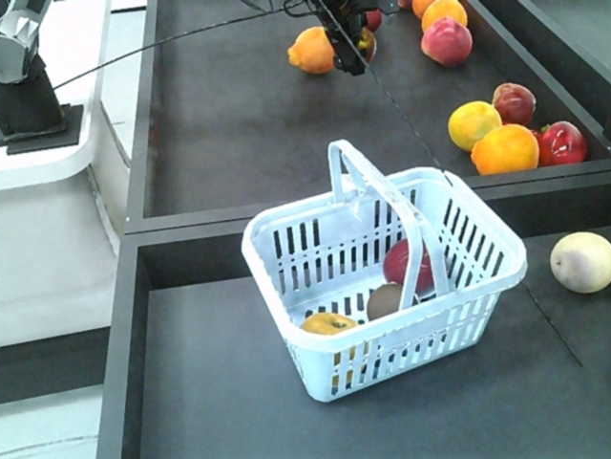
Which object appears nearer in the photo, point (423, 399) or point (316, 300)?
point (423, 399)

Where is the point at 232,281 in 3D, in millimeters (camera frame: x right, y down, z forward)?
(-101, 72, 787)

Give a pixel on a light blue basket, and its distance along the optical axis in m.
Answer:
(423, 221), 0.503 m

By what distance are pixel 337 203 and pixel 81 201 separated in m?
0.68

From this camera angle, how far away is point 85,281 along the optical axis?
123.9cm

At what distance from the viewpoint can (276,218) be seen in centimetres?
66.4

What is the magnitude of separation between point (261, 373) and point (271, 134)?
0.50m

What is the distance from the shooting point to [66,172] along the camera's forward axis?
87.3cm

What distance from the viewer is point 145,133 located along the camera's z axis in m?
0.94

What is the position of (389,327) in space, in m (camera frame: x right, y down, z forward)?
(0.080, 0.094, 0.544)

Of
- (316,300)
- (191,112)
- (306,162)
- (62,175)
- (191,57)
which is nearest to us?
(316,300)

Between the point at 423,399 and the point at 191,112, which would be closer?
the point at 423,399

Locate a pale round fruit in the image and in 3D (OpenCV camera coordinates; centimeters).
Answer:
(579,257), at (34.2, 3.5, 70.5)

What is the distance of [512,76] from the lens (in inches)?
44.47

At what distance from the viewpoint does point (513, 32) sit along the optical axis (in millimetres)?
1298

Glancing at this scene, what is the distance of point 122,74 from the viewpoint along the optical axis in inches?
105.68

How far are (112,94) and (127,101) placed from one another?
0.11m

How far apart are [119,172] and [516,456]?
1139 mm

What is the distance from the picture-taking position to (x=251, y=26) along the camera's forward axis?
4.531 feet
